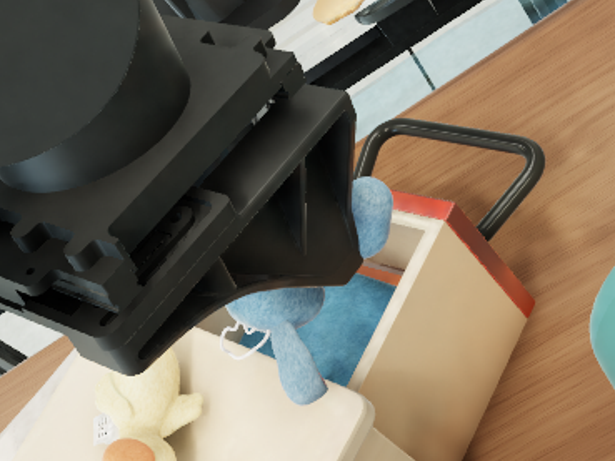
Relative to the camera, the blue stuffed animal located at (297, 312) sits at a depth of 38 cm.
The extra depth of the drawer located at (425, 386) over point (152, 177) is 17 cm.
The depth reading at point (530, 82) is 56 cm.
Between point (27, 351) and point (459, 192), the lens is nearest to point (459, 192).
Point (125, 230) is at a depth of 27 cm.
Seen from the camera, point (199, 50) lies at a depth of 31 cm.
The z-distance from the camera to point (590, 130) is 53 cm.
